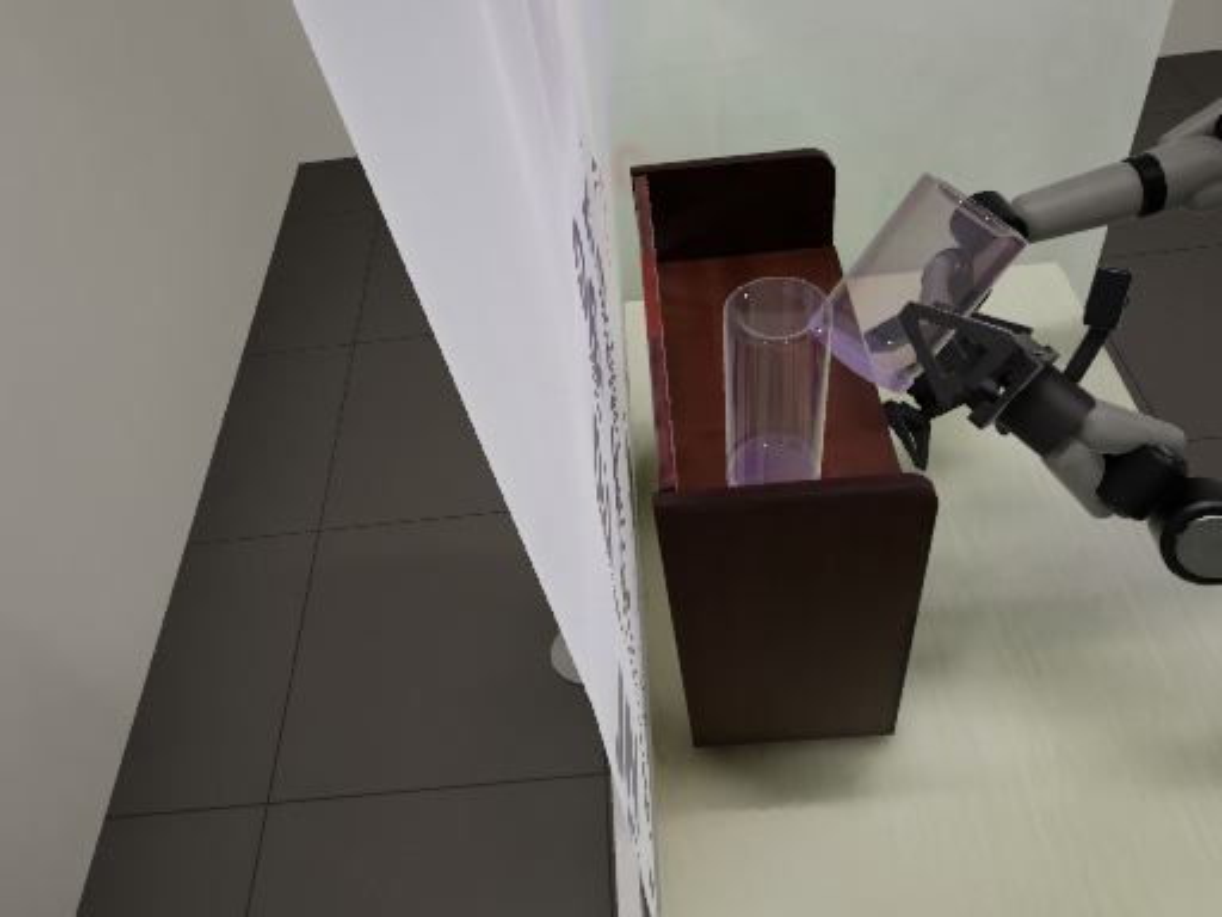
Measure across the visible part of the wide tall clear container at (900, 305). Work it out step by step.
Real span ≈ 14.6 cm
Endpoints: (852, 369), (978, 204)
Apparent span = sqrt((978 - 852)^2 + (369 - 204)^2) = 208 px
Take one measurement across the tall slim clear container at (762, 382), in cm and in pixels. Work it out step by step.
Real span ≈ 6.9 cm
Endpoints: (725, 382), (828, 382)
Apparent span = 828 - 725 = 103 px
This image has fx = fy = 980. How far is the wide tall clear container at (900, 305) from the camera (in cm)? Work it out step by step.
Depth = focal length * real span / apparent span = 980 * 14.6 / 208 = 68.8 cm
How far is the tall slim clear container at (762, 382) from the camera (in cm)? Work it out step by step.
Depth = focal length * real span / apparent span = 980 * 6.9 / 103 = 65.7 cm
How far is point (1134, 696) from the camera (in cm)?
91.2
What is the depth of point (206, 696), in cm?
187.6
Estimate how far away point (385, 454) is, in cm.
224.1
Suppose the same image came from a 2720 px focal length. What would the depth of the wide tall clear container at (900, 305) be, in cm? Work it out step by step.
Depth = focal length * real span / apparent span = 2720 * 14.6 / 208 = 190.9 cm
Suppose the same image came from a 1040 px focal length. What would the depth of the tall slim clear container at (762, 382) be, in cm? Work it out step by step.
Depth = focal length * real span / apparent span = 1040 * 6.9 / 103 = 69.7 cm
